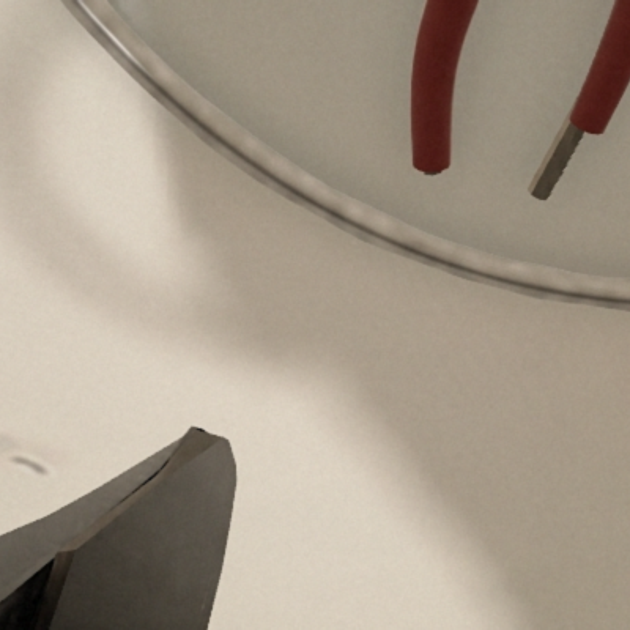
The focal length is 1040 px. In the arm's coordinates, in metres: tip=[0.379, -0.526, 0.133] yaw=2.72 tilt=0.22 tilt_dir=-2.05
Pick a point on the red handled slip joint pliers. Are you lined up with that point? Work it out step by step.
Red handled slip joint pliers: pixel (591, 103)
Going straight down, the gripper lands at: (476, 76)
Error right in the picture ≈ 0.026 m
Error up in the picture ≈ -0.002 m
Picture right, in the arm's axes = (cos(yaw), sin(yaw)) = (cos(2.72), sin(2.72)) = (-0.912, 0.409)
Picture up, in the arm's axes = (-sin(yaw), cos(yaw)) = (-0.409, -0.912)
Move = error right · picture right + error up · picture up = 0.026 · (-0.912, 0.409) + (-0.002) · (-0.409, -0.912) = (-0.023, 0.012) m
New position = tip + move = (0.379, -0.526) + (-0.023, 0.012) = (0.356, -0.514) m
Length of the move = √((-0.023)² + 0.012²) = 0.026 m
Lined up (within 0.02 m)? 0.026 ≥ 0.02, so no
